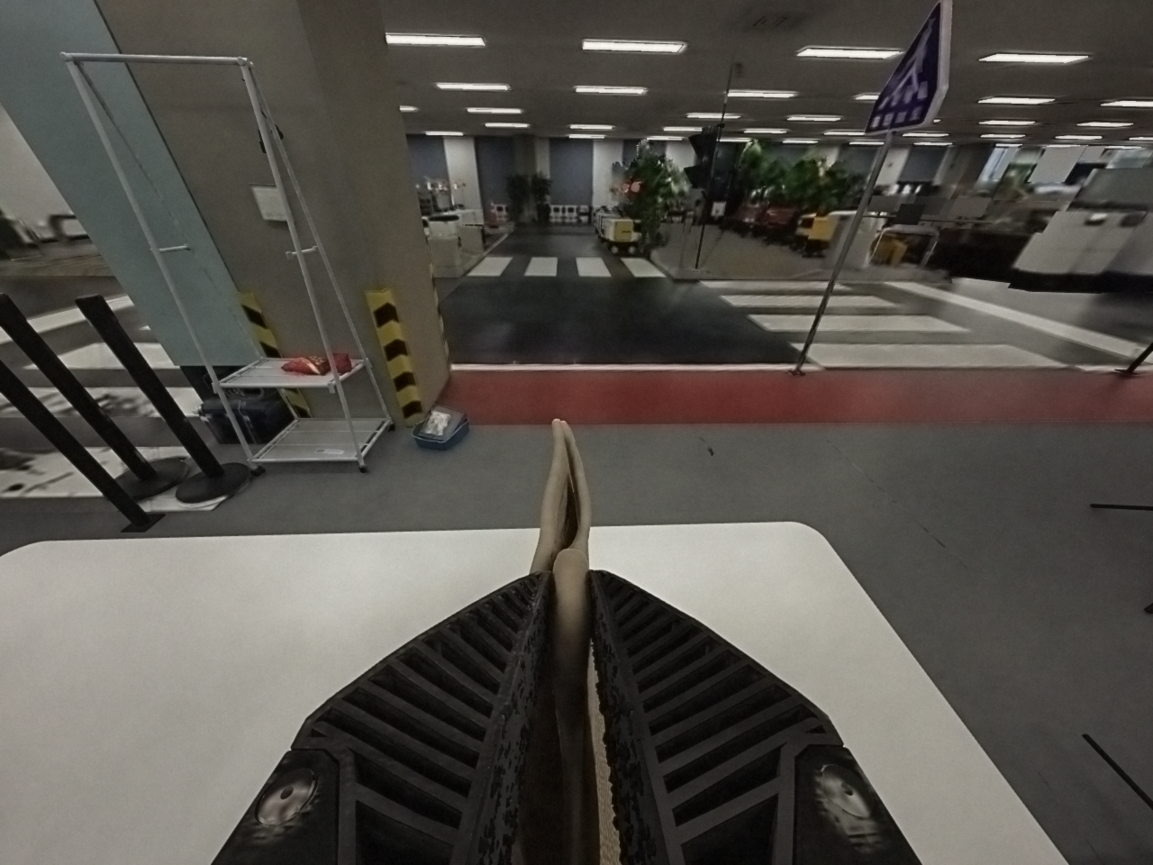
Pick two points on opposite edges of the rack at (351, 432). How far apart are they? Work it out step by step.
True size ~ 61.8 cm
Edges: (167, 283), (311, 218)
Size in the image = sqrt((311 - 167)**2 + (283 - 218)**2) = 158 px
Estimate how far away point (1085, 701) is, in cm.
104.9
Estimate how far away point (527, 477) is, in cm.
184.3
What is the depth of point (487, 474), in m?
1.858
